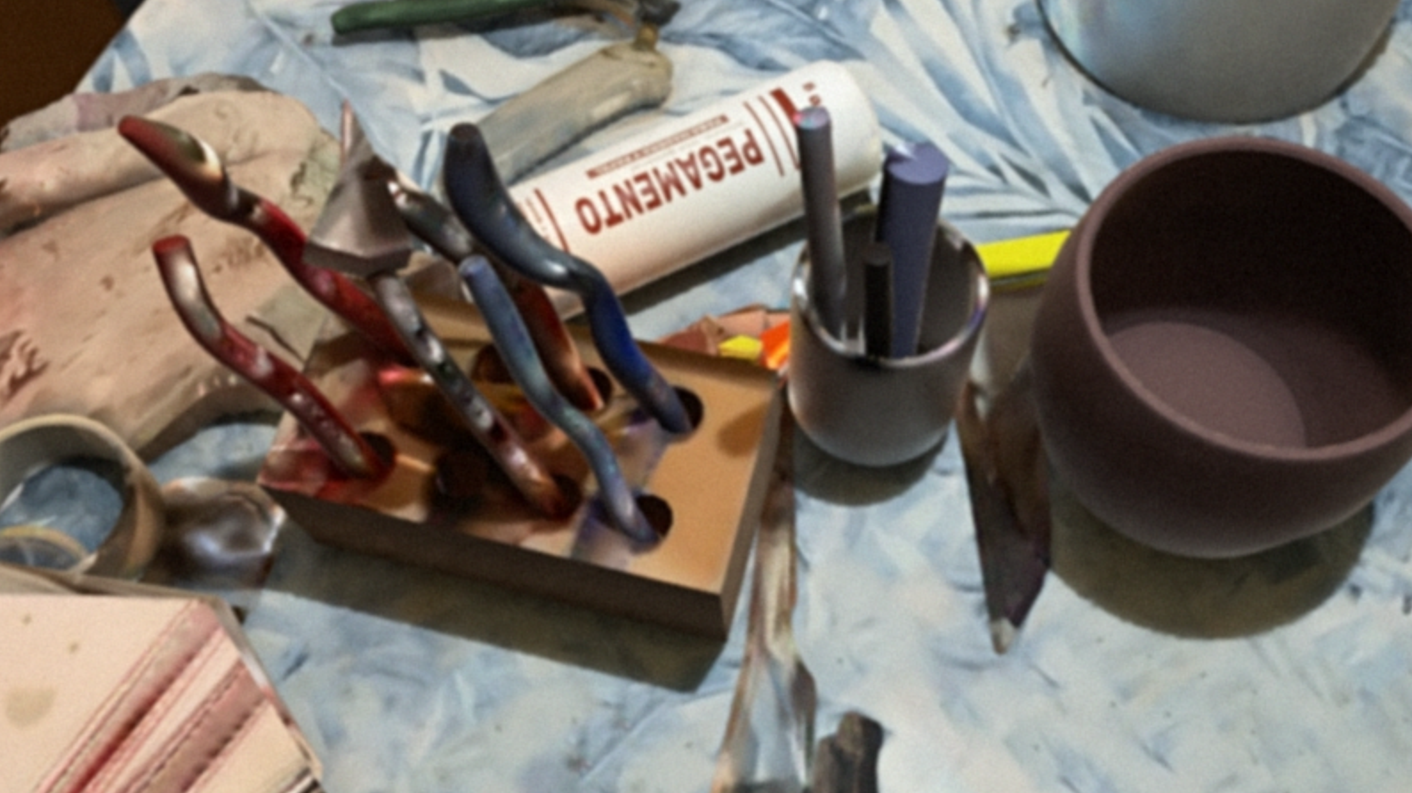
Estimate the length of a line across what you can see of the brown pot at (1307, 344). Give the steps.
Real size ≈ 15.4 cm
Edges: (1143, 543), (1337, 156)
Size in pixels = sqrt((1337 - 1143)^2 + (543 - 156)^2) = 433 px
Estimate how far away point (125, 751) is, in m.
0.465
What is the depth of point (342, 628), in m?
0.532
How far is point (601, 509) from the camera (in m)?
0.476
